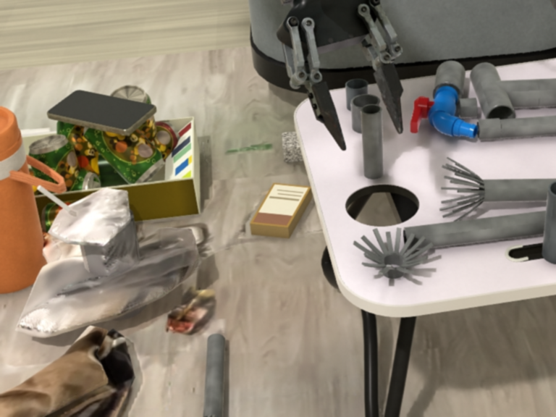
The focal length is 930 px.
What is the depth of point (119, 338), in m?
1.122
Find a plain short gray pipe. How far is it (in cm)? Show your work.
Location: (370, 111)
Opposite edges: (371, 104), (373, 179)
Apparent size = √((373 - 371)² + (179 - 104)²) = 75 px
True size ≈ 8.0 cm
Depth = focal length · true size / apparent size = 930 · 8.0 / 75 = 99.2 cm
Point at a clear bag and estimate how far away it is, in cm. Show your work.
Location: (74, 287)
Opposite edges: (104, 321), (124, 190)
Apparent size = √((124 - 104)² + (321 - 190)²) = 133 px
True size ≈ 16.1 cm
Depth = focal length · true size / apparent size = 930 · 16.1 / 133 = 112.6 cm
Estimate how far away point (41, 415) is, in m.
1.007
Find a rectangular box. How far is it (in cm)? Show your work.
Location: (275, 210)
Opposite edges: (263, 200), (299, 220)
Apparent size = √((299 - 263)² + (220 - 200)²) = 41 px
True size ≈ 6.1 cm
Depth = focal length · true size / apparent size = 930 · 6.1 / 41 = 138.4 cm
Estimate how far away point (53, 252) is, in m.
1.251
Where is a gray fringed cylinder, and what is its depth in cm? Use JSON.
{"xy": [526, 191], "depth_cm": 88.6}
